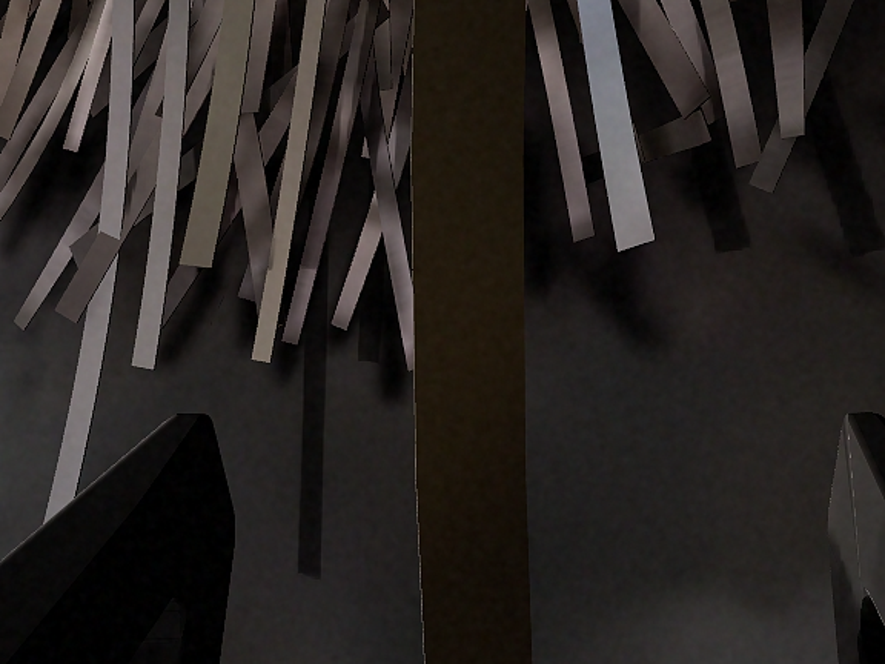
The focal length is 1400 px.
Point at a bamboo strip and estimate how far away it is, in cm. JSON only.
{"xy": [481, 577], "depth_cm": 14.6}
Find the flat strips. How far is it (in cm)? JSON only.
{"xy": [340, 125], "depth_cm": 51.1}
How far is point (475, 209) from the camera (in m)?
0.138
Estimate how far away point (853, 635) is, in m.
0.110
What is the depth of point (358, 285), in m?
0.545
